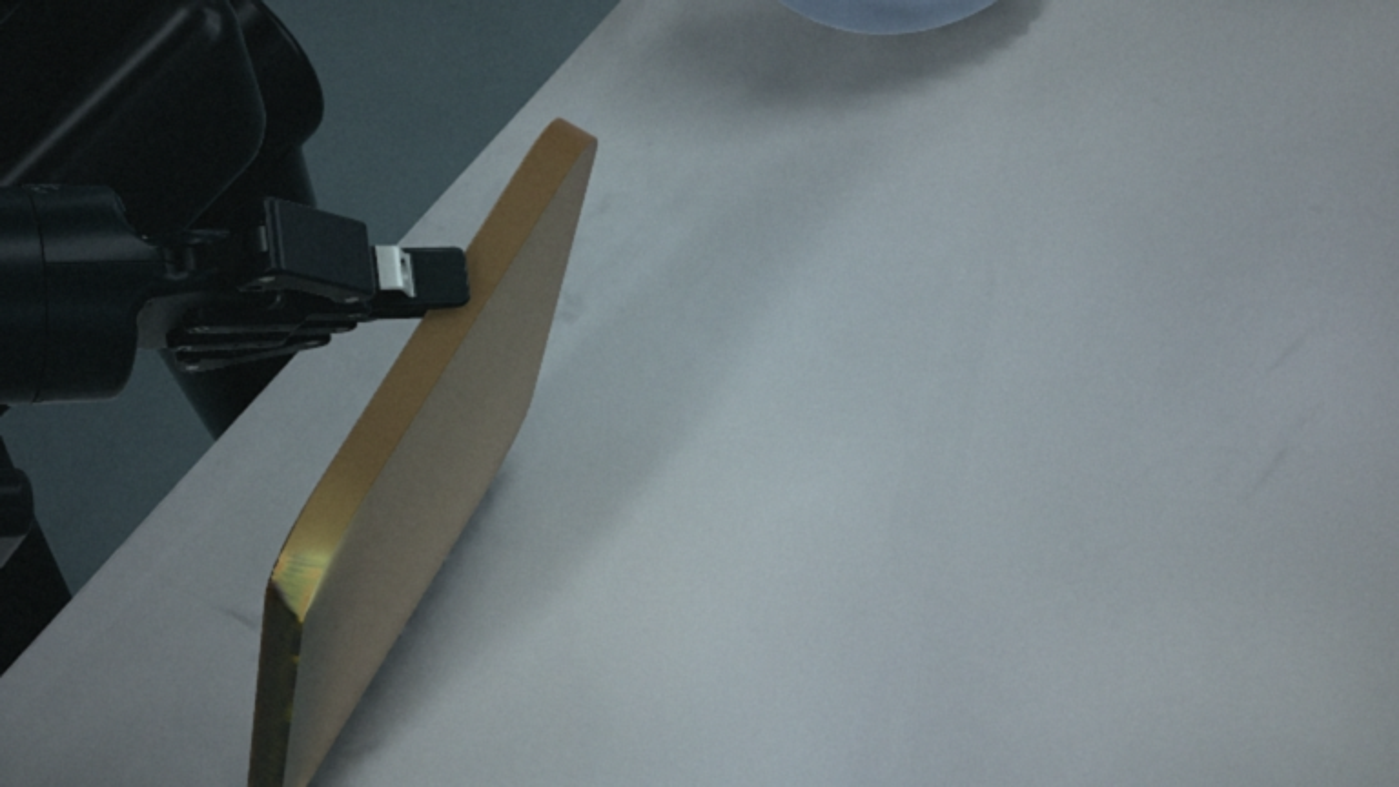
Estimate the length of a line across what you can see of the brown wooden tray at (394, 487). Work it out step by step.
Physical size: about 25.3 cm
Opposite edges: (251, 735), (590, 177)
Size in pixels = sqrt((590 - 251)^2 + (735 - 177)^2) = 653 px
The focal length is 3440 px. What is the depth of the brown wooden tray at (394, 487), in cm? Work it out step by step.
Distance = focal length * physical size / size in pixels = 3440 * 25.3 / 653 = 133.3 cm
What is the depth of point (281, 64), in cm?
176.5
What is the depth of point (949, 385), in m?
1.570
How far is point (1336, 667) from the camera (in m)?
1.468
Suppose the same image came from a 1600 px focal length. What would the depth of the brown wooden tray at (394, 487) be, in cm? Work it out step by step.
Distance = focal length * physical size / size in pixels = 1600 * 25.3 / 653 = 62.0 cm
